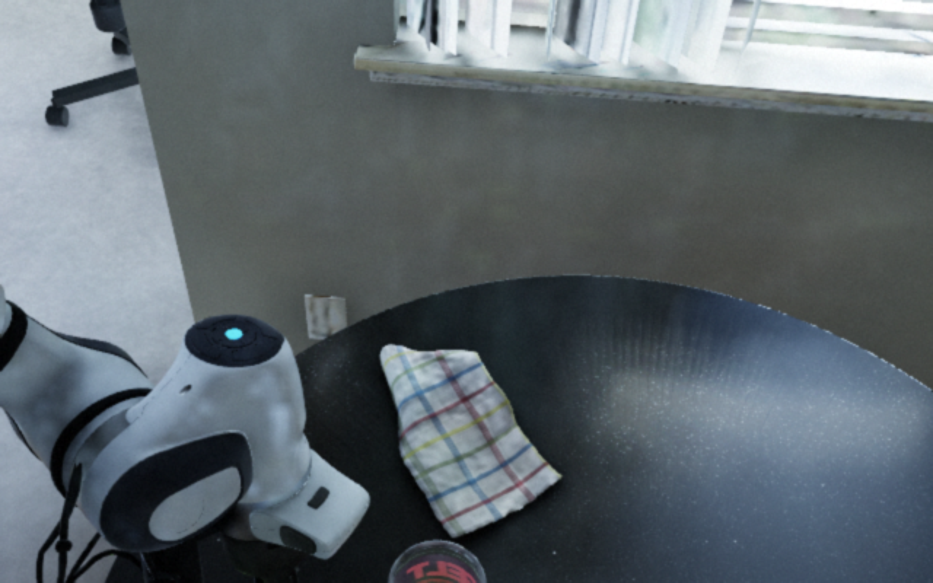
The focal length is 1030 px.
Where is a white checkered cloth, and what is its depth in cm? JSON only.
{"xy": [446, 439], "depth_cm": 113.1}
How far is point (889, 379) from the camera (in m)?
1.24
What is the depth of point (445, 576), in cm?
87.0
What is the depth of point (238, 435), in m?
0.73
